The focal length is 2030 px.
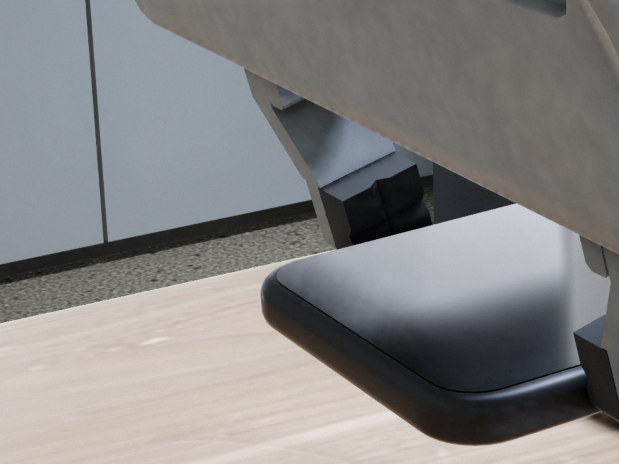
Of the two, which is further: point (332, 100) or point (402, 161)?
point (402, 161)

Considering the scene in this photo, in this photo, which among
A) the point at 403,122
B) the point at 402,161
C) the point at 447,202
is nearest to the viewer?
the point at 403,122

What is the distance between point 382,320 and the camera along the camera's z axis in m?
0.362

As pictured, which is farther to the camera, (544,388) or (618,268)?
(544,388)

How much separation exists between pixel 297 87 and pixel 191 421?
0.556 ft

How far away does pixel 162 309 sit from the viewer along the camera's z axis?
0.585 m

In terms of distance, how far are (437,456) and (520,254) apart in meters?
0.117

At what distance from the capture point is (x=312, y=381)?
0.535 metres

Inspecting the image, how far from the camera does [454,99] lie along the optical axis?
31.1 cm

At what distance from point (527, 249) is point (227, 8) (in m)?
0.074

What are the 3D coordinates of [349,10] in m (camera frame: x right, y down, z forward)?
(0.006, -0.036, 0.331)

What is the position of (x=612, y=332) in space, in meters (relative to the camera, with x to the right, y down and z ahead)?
(0.048, 0.016, 0.320)

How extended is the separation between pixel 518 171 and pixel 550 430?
21.2 cm

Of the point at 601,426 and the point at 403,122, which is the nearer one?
the point at 403,122

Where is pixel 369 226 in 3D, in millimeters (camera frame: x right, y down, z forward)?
(12, -1, 403)

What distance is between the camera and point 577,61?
0.275 meters

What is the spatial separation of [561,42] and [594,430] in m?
0.242

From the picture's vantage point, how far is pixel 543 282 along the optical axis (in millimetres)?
374

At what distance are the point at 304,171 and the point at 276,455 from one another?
112 mm

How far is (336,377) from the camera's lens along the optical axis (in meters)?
0.537

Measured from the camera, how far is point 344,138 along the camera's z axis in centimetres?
40.6

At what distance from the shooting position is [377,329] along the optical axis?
14.12 inches

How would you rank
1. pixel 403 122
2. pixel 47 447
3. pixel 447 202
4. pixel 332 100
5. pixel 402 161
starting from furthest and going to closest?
pixel 447 202
pixel 47 447
pixel 402 161
pixel 332 100
pixel 403 122
